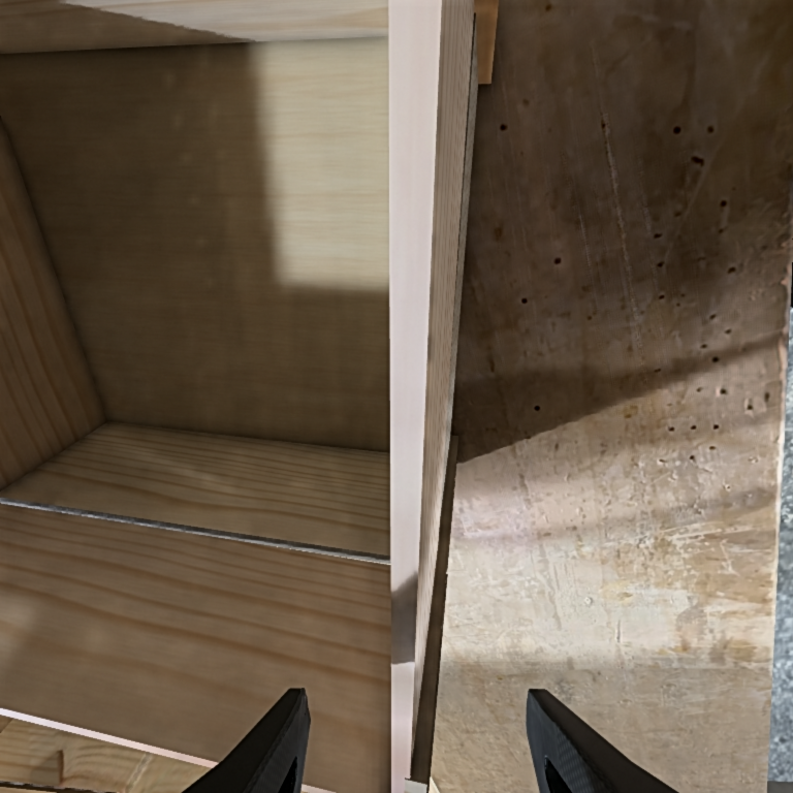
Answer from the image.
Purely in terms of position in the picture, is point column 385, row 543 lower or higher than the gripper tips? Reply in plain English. In the picture, point column 385, row 543 appears higher than the gripper tips.
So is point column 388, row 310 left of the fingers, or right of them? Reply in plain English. Left, I think.
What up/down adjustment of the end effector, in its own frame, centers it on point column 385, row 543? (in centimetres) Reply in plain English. It's 2.8cm down in the gripper's frame.
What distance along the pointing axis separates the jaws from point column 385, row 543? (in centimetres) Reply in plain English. Approx. 15.5cm.
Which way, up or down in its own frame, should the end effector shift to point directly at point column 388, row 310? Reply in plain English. It's up in the gripper's frame.
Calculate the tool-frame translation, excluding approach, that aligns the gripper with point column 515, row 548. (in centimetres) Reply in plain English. It's 10.7cm right and 8.8cm down.
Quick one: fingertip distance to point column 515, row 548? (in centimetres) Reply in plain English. Something like 30.3cm.
